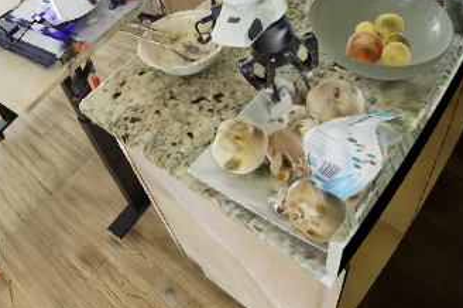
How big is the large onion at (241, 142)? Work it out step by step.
Real size ≈ 8.8 cm
Edges: (220, 164), (259, 125)
Apparent size = √((259 − 220)² + (164 − 125)²) = 55 px
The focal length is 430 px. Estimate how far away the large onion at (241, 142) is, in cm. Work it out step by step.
Depth = focal length × real size ÷ apparent size = 430 × 8.8 ÷ 55 = 68.8 cm
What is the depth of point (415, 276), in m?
1.433
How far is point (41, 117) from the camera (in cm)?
232.0
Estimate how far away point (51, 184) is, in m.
2.015
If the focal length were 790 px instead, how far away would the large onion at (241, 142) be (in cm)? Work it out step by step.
Depth = focal length × real size ÷ apparent size = 790 × 8.8 ÷ 55 = 126.4 cm
